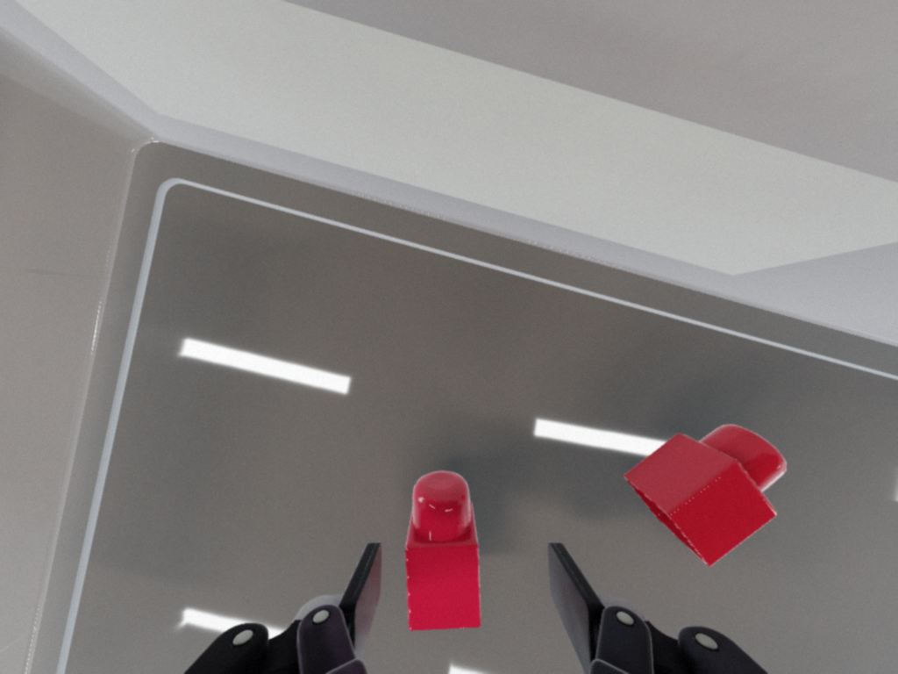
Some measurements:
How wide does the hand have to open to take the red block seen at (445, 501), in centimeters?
Just about 3.1 cm.
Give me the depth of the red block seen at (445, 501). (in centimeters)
I'd estimate 12.5 cm.
